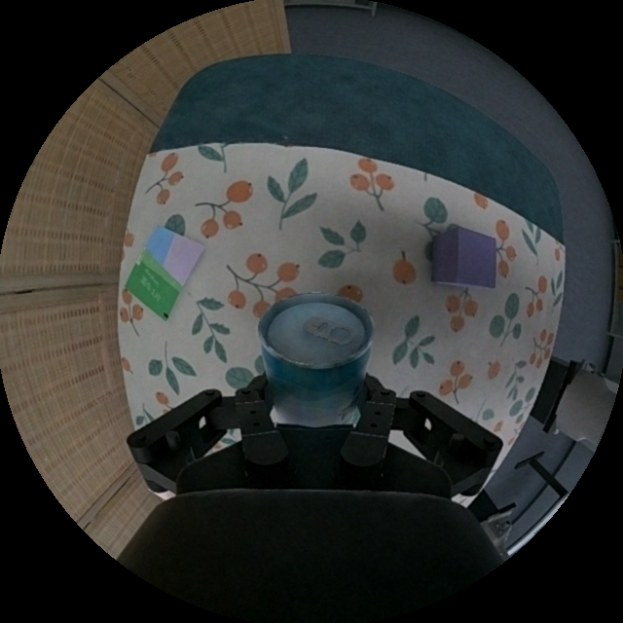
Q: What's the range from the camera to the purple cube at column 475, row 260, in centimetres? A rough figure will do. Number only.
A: 16
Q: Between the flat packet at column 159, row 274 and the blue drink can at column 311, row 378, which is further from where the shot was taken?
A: flat packet
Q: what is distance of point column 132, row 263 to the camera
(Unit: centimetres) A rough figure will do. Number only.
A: 22
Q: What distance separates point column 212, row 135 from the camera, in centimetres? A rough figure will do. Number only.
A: 20
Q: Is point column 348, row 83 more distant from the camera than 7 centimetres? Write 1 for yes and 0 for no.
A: 1
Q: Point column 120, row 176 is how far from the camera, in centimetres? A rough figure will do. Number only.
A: 31
